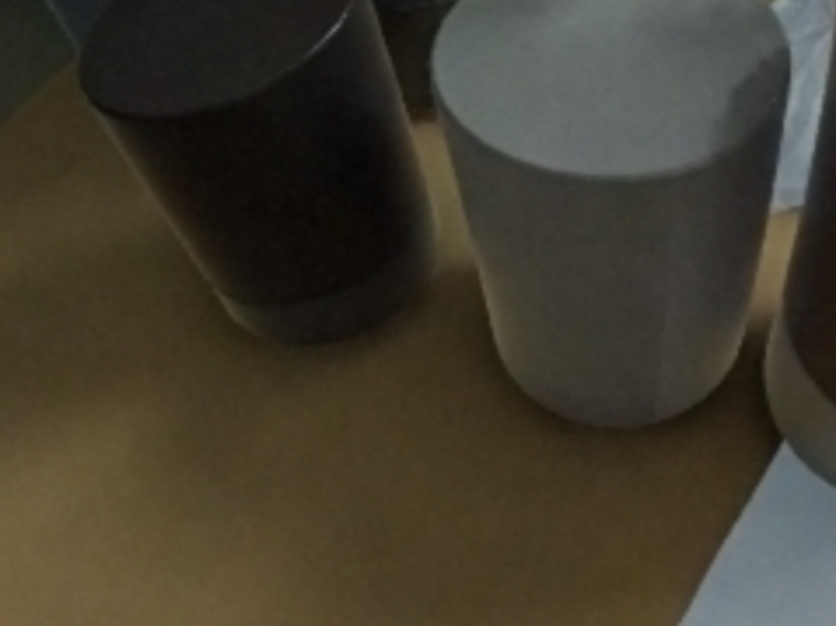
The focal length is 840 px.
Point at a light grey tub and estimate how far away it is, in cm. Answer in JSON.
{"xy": [599, 134], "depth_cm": 11.5}
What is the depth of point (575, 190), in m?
0.114
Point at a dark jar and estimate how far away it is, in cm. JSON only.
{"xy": [302, 75], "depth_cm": 14.9}
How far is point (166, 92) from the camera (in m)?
0.154
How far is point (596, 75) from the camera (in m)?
0.123
